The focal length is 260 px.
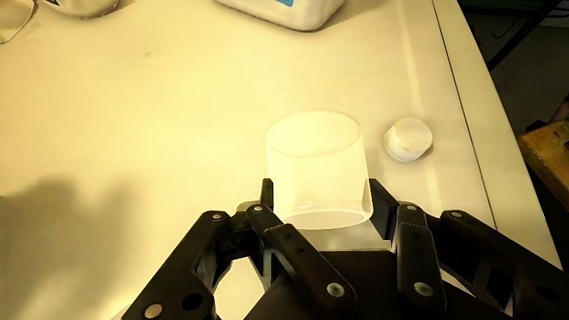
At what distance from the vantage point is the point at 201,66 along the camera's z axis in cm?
26.7

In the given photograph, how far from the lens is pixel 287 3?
0.273 meters

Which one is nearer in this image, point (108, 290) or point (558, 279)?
point (558, 279)

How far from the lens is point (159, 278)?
79mm

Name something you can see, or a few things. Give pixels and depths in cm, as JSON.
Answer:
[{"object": "clear measuring cap", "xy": [331, 152], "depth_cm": 14.2}]

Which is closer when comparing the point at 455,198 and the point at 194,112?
the point at 455,198

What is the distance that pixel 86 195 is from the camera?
20.2 cm

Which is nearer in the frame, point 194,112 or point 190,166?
point 190,166

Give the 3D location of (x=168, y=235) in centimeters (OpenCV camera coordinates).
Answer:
(-8.6, 5.6, 19.1)

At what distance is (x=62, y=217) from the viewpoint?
0.193 meters

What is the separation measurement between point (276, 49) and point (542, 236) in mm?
291

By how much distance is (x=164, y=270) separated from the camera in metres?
0.082

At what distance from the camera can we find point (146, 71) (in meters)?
0.261

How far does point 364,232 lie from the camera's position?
0.198m

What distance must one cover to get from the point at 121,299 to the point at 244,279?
8.2 cm

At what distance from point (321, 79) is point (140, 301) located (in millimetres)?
243

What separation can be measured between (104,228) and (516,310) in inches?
9.23

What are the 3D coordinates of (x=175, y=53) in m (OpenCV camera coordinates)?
(-0.116, -0.113, 0.274)
